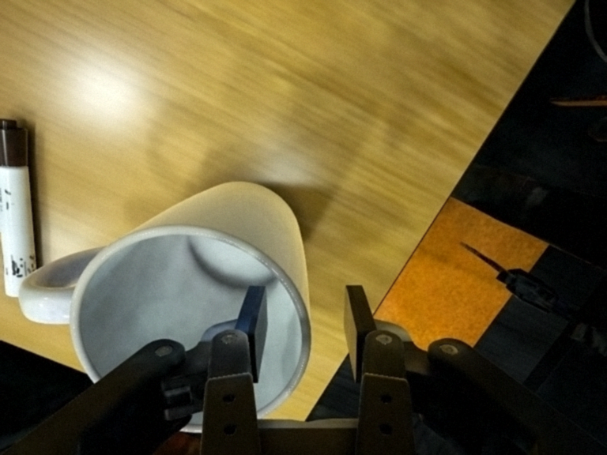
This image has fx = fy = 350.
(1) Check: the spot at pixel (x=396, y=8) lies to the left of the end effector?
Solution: No
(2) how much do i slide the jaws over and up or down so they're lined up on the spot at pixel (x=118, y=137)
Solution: Left 4.8in and up 2.7in
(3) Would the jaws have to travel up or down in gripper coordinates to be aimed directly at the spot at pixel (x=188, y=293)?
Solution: Down
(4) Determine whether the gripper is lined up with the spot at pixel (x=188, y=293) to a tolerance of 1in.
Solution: No
